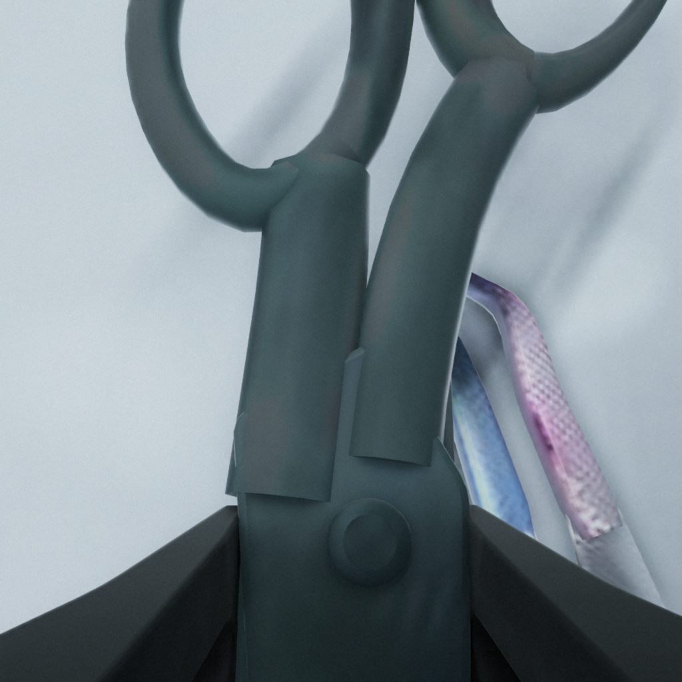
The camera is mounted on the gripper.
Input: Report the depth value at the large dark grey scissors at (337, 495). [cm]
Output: 8.4 cm.
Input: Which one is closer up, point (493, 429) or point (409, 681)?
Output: Point (409, 681).
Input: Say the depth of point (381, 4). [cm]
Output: 10.5 cm.
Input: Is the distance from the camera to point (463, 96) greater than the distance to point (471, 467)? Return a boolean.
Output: False
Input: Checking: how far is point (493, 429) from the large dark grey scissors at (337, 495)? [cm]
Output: 5.4 cm.
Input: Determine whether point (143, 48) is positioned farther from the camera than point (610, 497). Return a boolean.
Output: False
